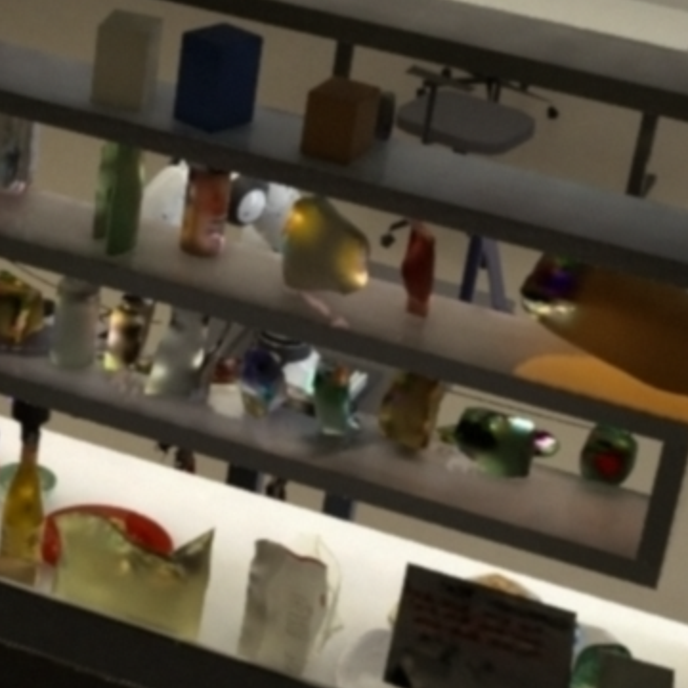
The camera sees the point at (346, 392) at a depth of 3.2 metres.
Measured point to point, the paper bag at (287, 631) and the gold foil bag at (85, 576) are 0.4 metres apart.
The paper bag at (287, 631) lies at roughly 3.4 metres from the camera.
